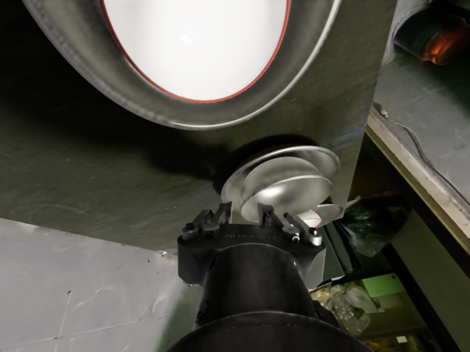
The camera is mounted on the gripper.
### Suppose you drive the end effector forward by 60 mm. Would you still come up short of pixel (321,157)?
no

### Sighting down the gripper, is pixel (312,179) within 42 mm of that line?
no

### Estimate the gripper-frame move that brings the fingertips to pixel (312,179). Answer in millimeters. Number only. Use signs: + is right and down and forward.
(101, -21, 47)

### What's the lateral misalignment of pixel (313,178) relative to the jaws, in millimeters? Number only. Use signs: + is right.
101

